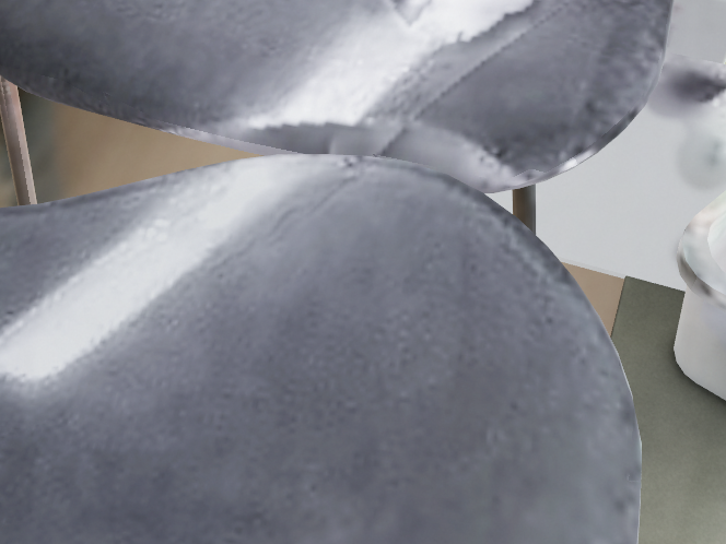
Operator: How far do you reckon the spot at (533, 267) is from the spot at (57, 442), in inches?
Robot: 9.9 in
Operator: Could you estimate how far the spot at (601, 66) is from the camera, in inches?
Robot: 22.7 in
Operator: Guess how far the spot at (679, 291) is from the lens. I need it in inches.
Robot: 40.7 in
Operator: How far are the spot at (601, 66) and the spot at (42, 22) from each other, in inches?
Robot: 13.1 in
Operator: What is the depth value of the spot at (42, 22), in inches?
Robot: 24.7 in
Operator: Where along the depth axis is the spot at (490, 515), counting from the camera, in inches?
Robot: 19.1 in
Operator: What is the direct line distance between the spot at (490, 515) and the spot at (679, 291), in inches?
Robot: 24.0 in
